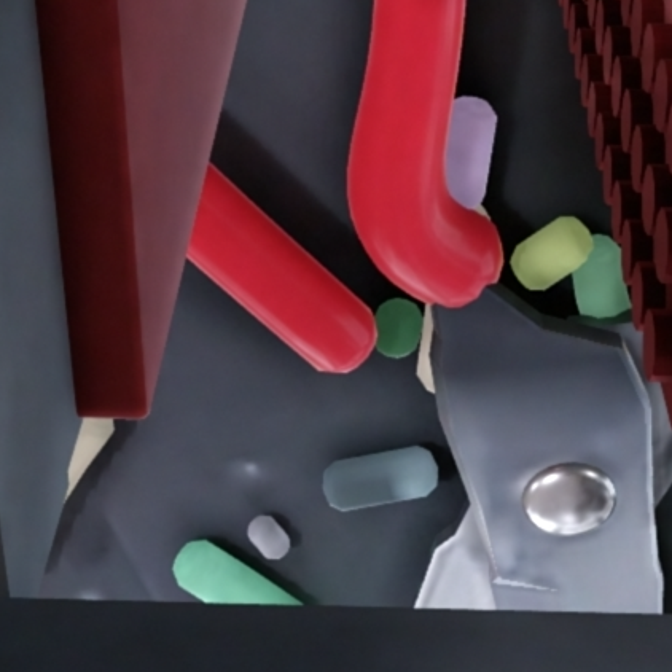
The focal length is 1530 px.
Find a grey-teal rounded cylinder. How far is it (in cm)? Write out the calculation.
Location: (375, 486)
Endpoints: (323, 488), (437, 468)
Span in the image = sqrt((437 - 323)^2 + (488 - 468)^2) = 116 px
True span ≈ 1.4 cm
Depth = focal length * true span / span in the image = 1530 * 1.4 / 116 = 18.5 cm
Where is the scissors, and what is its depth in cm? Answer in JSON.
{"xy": [531, 419], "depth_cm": 17.3}
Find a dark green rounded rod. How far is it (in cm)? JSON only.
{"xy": [400, 325], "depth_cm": 17.3}
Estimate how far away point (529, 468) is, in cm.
17.7
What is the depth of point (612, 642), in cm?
2.6
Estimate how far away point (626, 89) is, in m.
0.07
